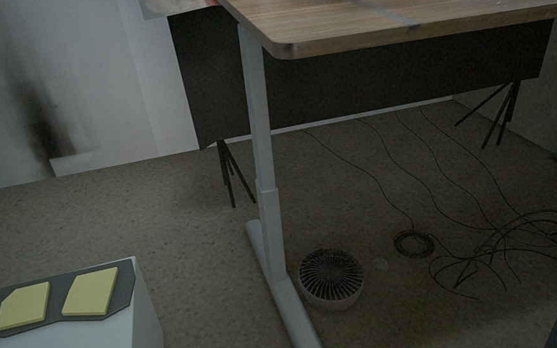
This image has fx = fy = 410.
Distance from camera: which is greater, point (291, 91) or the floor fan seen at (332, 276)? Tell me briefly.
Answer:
Point (291, 91), I'd say.
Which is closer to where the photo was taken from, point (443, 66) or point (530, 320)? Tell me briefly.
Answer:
I'd say point (530, 320).
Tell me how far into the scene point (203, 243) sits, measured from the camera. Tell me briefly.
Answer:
1.56 m from the camera.
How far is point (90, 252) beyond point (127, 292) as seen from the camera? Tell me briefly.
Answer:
Just about 0.63 m.
